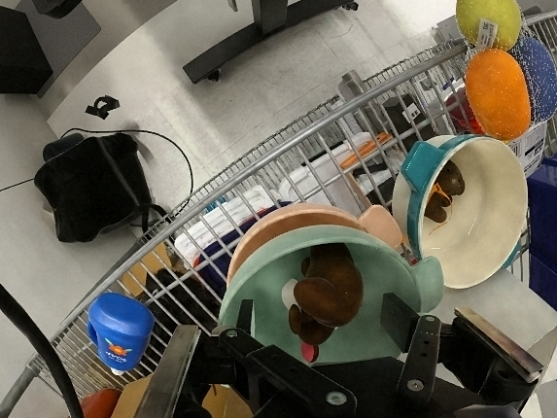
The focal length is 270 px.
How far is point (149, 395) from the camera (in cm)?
6.6
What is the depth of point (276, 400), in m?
0.07
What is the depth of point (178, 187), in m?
0.94
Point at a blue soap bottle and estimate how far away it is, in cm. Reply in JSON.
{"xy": [121, 334], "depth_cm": 22.3}
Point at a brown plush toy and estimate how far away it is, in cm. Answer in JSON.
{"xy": [343, 295], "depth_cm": 12.5}
